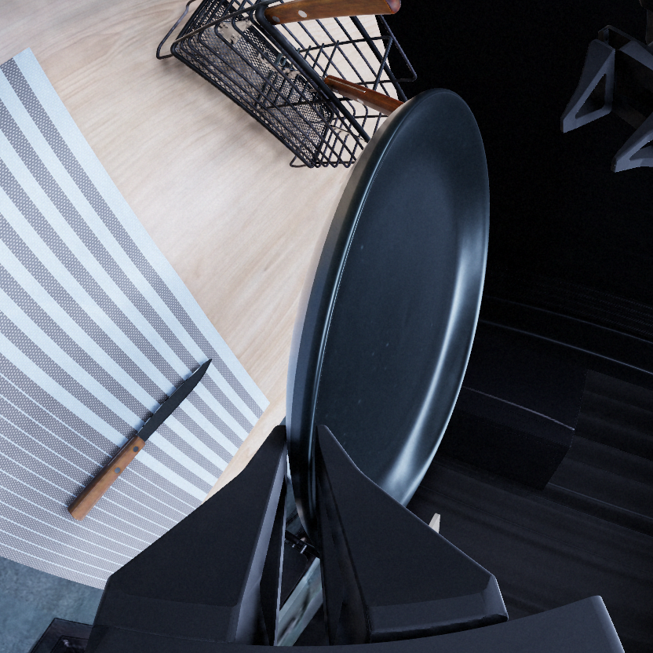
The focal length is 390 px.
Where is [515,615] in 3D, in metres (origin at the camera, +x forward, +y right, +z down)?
(1.317, 0.908, 1.299)

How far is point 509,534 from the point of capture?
62.52 inches

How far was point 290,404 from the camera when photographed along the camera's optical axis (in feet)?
0.304

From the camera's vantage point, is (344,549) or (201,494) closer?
(344,549)

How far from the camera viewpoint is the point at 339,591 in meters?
0.081

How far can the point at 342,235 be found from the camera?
82mm

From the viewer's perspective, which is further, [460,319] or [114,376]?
[114,376]

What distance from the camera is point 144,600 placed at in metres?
0.036

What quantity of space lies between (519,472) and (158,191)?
189.9 cm

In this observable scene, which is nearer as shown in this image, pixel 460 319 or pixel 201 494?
pixel 460 319

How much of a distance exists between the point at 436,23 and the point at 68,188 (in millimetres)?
1338

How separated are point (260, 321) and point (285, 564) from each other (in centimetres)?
86.1

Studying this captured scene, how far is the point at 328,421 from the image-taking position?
0.137m

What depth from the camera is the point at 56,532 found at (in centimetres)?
25.6

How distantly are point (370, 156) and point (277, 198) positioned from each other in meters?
0.349

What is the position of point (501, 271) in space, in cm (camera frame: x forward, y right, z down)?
(144.1, 68.9, -22.6)

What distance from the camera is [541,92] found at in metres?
1.018

